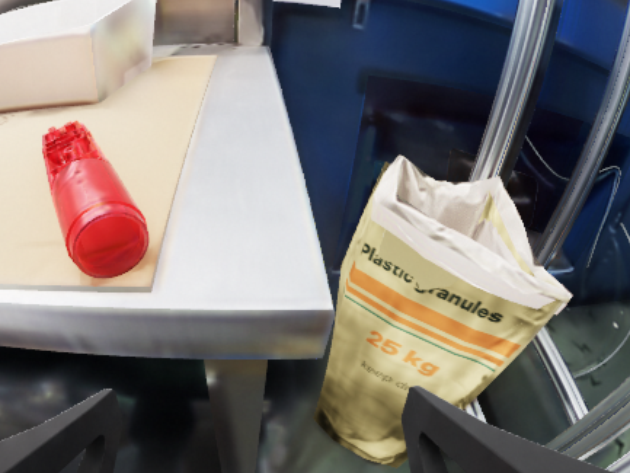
Question: Relative to the camera, is the paper raw material bag near (459, 297) farther off than the spot at pixel (21, 104)?
Answer: yes

Question: distance from camera to the rectangular tray near (50, 54)? I need it in inches.
Answer: about 10.1 inches

Question: I'm trying to figure out if the spot at pixel (479, 428) or the spot at pixel (525, 219) is closer to the camera. Which?
Answer: the spot at pixel (479, 428)

Question: Could you estimate how far the spot at pixel (479, 138) is from the camera? I need it in inches.
Answer: about 45.4 inches

